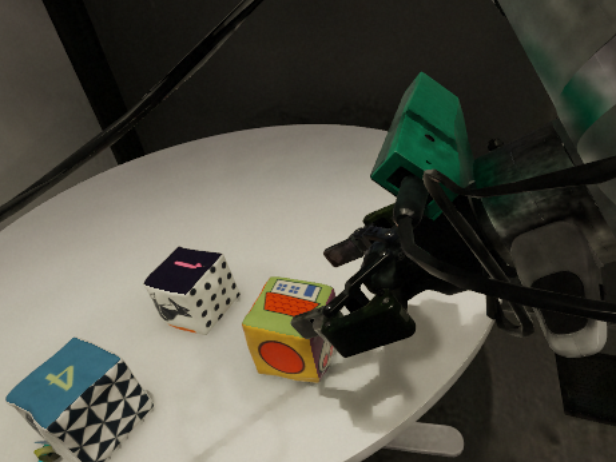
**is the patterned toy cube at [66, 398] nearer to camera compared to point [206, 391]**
yes

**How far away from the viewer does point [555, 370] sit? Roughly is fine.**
roughly 114 cm

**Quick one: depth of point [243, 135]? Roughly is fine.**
roughly 110 cm

